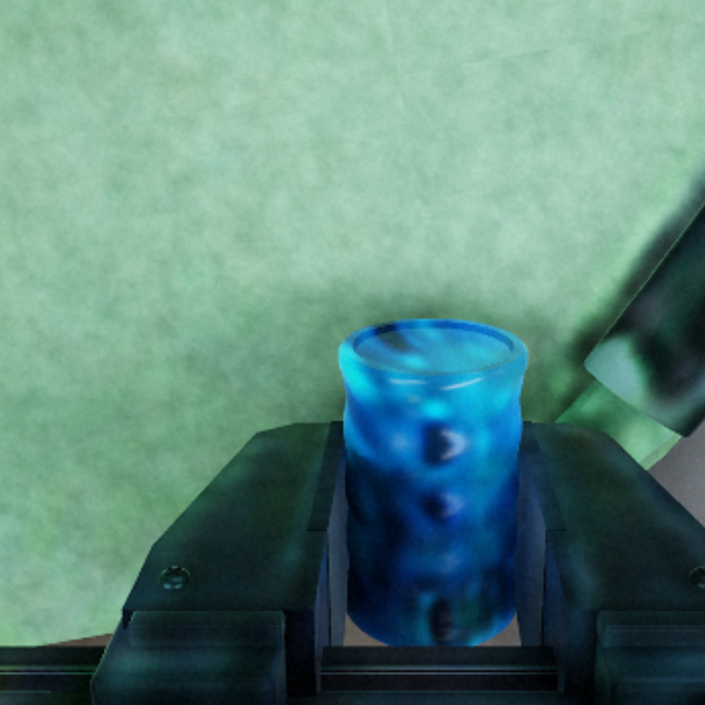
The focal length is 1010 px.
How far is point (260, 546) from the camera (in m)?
0.09
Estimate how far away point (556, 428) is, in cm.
12.4
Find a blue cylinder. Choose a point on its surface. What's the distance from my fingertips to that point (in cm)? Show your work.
Where the fingertips would meet: at (430, 491), depth: about 13.2 cm
Blue cylinder: at (446, 513), depth: about 11.4 cm
Ahead = object depth - fingertip depth = 11.4 - 13.2 = -1.8 cm
Right of the fingertips: about 0.1 cm
Down from the fingertips: about 0.0 cm
Total distance = sqrt(ahead^2 + right^2 + down^2) = sqrt((-1.8)^2 + 0.1^2 + 0.0^2) = 1.8 cm
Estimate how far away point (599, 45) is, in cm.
12.2
